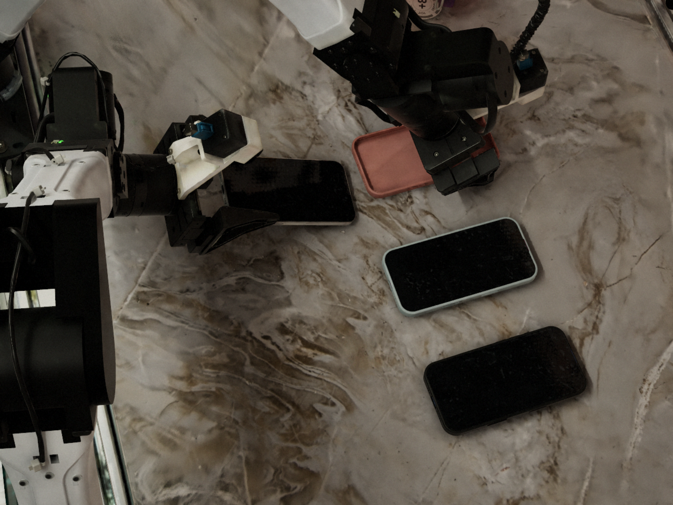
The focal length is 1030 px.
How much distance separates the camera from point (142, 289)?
1.019m

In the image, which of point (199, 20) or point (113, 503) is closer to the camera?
point (113, 503)

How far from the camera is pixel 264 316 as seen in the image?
1016 millimetres

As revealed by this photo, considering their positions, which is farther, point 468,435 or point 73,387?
point 468,435

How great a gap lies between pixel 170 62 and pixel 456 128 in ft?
1.103

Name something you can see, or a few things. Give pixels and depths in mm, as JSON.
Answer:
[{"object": "dark phone", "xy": [425, 274], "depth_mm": 1035}, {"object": "light blue phone case", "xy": [491, 291], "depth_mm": 1031}, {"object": "black phone case", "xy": [426, 379], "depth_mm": 989}]

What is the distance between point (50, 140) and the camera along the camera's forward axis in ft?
2.861

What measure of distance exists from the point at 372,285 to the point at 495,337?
133 mm

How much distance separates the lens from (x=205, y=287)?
3.362 ft

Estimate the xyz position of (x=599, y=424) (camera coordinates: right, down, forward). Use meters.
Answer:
(0.254, 0.166, 0.993)

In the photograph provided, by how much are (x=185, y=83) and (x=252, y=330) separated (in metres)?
0.297

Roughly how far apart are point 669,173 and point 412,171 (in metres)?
0.282

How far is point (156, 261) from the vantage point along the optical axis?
40.67 inches

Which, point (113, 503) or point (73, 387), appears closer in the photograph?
point (73, 387)

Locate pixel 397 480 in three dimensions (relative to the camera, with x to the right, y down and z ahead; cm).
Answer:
(5.7, 21.2, 95.7)

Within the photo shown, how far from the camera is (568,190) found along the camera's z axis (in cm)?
110.0

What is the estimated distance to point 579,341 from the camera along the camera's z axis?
1028mm

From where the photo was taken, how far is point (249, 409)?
3.200 feet
